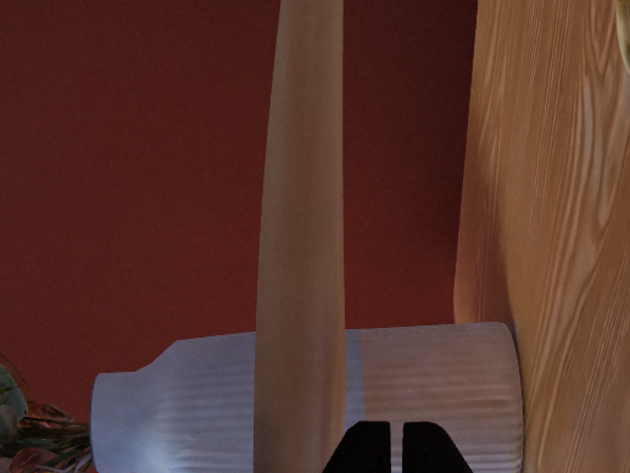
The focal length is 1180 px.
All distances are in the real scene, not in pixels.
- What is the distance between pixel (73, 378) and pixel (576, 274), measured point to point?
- 63.3 cm.
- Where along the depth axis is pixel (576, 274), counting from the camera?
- 49.4 cm.
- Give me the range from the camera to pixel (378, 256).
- 101.2 cm.
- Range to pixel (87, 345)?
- 102.6 cm.
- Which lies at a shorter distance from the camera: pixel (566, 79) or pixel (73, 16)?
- Pixel (566, 79).
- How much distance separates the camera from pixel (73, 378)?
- 103.1 cm.
